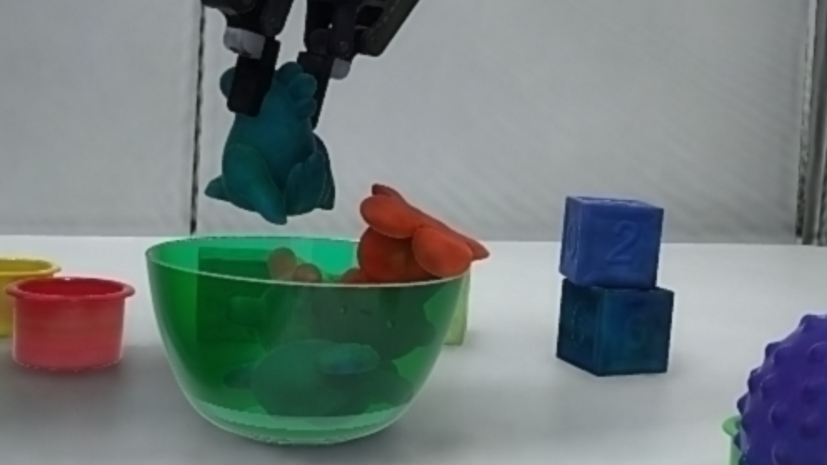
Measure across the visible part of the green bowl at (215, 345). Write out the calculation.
Real span ≈ 12.7 cm
Endpoints: (162, 340), (445, 340)
Span in the image = 445 - 162 = 283 px
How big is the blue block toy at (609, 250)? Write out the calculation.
Real span ≈ 5.9 cm
Endpoints: (607, 286), (614, 198)
Span in the image = √((614 - 607)² + (286 - 198)²) = 88 px
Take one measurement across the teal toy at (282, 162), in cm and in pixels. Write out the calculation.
Real span ≈ 6.8 cm
Endpoints: (261, 216), (316, 81)
Span in the image = √((316 - 261)² + (216 - 81)²) = 146 px
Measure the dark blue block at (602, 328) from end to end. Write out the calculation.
Real span ≈ 7.4 cm
Endpoints: (558, 325), (670, 335)
Span in the image = √((670 - 558)² + (335 - 325)²) = 112 px
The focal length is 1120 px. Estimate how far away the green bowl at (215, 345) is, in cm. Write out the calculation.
Depth = focal length × real span / span in the image = 1120 × 12.7 / 283 = 50.3 cm
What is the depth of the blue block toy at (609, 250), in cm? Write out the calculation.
Depth = focal length × real span / span in the image = 1120 × 5.9 / 88 = 75.1 cm
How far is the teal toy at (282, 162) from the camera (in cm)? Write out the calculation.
Depth = focal length × real span / span in the image = 1120 × 6.8 / 146 = 52.2 cm
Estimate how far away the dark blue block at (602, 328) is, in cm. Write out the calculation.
Depth = focal length × real span / span in the image = 1120 × 7.4 / 112 = 74.0 cm
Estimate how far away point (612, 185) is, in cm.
145.5
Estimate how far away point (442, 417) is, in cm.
58.7
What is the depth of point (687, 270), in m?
1.24
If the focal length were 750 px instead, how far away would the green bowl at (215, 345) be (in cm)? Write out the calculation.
Depth = focal length × real span / span in the image = 750 × 12.7 / 283 = 33.7 cm
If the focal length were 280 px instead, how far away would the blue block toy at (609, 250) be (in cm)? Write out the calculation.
Depth = focal length × real span / span in the image = 280 × 5.9 / 88 = 18.8 cm
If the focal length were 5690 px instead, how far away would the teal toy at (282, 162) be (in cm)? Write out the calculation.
Depth = focal length × real span / span in the image = 5690 × 6.8 / 146 = 265.0 cm
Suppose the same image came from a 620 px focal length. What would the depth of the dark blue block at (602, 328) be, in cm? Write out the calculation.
Depth = focal length × real span / span in the image = 620 × 7.4 / 112 = 41.0 cm
